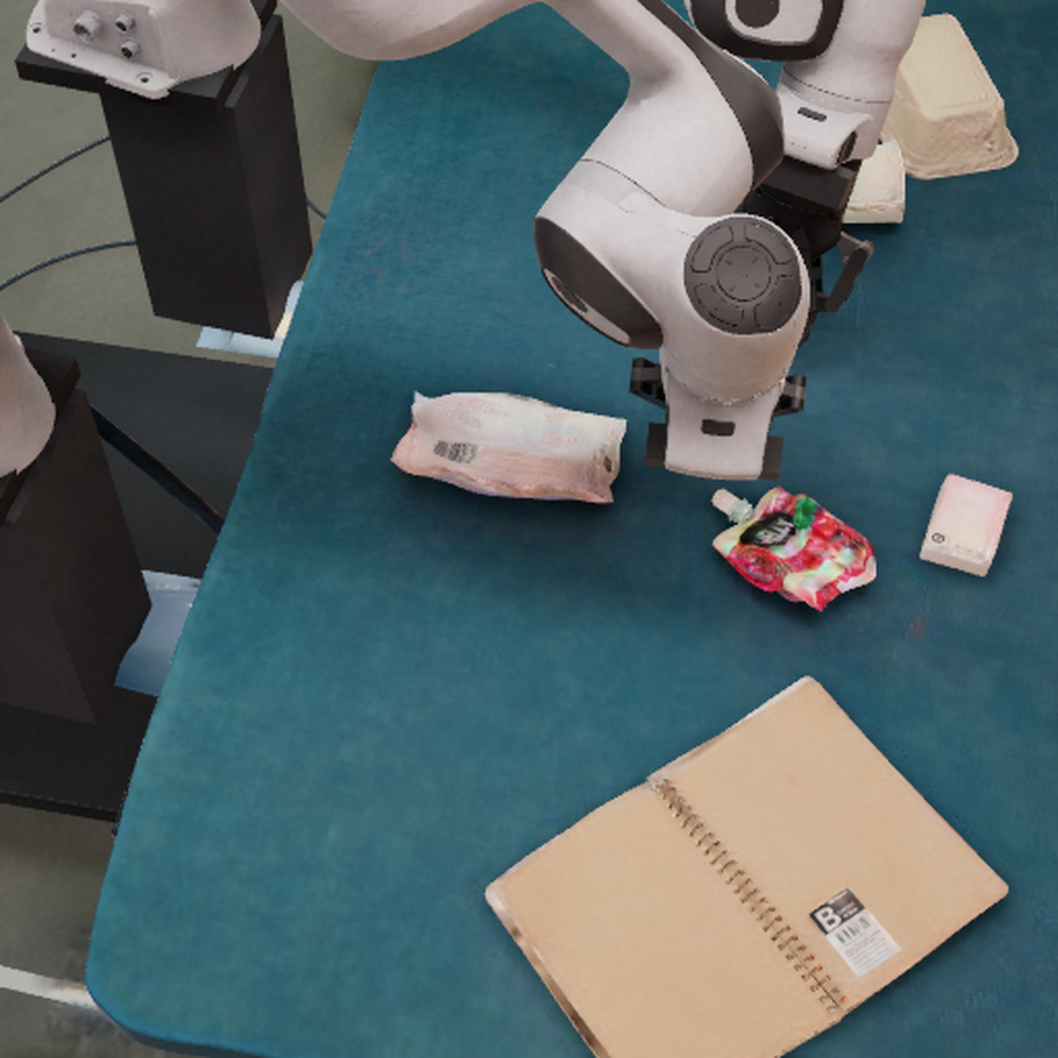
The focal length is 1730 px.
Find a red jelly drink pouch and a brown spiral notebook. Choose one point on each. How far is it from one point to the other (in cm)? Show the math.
Red jelly drink pouch: at (813, 571), depth ≈ 131.3 cm
Brown spiral notebook: at (800, 848), depth ≈ 120.8 cm
Difference across the image ≈ 19.2 cm
Depth difference = 131.3 − 120.8 = 10.5 cm
Distance = √(difference across the image² + depth difference²) = √(19.2² + 10.5²) = 21.9 cm
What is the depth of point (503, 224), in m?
1.563
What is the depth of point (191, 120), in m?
1.680
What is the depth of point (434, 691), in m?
1.286
